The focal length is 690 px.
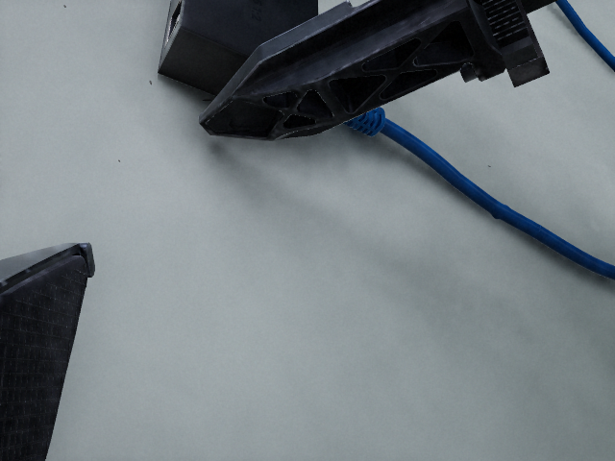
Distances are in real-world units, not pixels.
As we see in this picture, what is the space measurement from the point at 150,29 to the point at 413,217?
10.1 cm

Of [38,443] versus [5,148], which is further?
[5,148]

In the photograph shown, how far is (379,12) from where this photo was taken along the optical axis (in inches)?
6.24

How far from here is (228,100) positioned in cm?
17.7

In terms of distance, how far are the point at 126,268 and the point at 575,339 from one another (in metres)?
0.154

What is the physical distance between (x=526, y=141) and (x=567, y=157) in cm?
2.5

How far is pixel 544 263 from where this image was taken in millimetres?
248

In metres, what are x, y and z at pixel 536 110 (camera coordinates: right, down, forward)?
(0.104, -0.054, 0.313)

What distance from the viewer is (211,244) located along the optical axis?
0.176m

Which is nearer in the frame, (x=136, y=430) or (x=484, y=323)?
(x=136, y=430)

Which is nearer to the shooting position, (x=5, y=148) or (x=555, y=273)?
(x=5, y=148)

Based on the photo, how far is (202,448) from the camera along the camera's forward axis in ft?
0.474

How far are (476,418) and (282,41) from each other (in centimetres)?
11.3

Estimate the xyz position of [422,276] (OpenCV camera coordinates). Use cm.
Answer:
(3.5, 1.4, 21.0)

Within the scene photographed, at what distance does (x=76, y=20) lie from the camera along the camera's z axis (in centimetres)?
19.5

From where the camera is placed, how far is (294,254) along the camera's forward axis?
18.8cm

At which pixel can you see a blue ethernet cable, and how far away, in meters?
(480, 194), 0.243 meters

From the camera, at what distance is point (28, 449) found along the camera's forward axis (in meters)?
0.083
